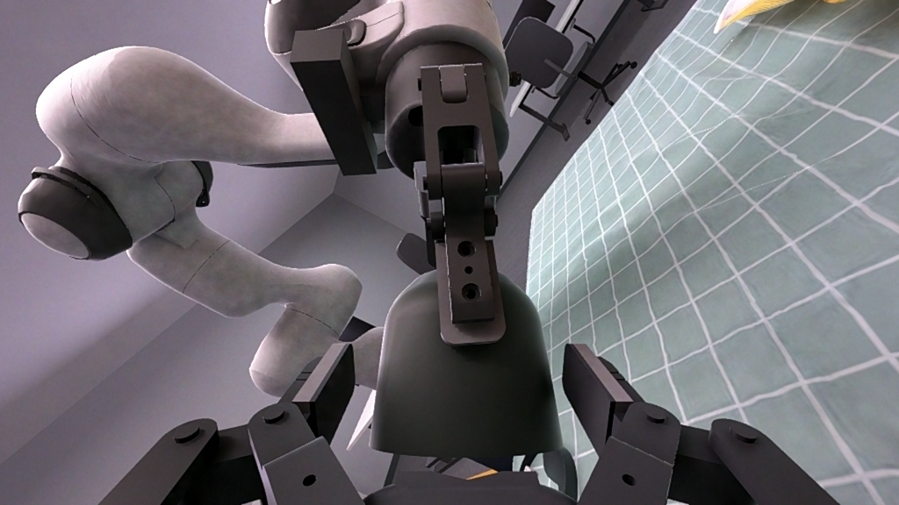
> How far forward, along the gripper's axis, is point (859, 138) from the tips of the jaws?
Close to 10.8 cm.
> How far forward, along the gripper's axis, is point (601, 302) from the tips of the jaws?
Close to 24.6 cm.
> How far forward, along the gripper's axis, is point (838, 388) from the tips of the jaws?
Close to 2.6 cm.
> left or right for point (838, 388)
Point (838, 388)? right.
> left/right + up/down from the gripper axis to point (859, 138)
Move the gripper 27.6 cm right and 10.1 cm up.
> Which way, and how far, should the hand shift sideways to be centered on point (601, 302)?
My estimate is 18.1 cm right.
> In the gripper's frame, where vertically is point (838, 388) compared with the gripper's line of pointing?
You need 3.5 cm down.
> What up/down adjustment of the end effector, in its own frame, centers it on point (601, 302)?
The up/down offset of point (601, 302) from the tool axis, in gripper coordinates, is 7.4 cm down.
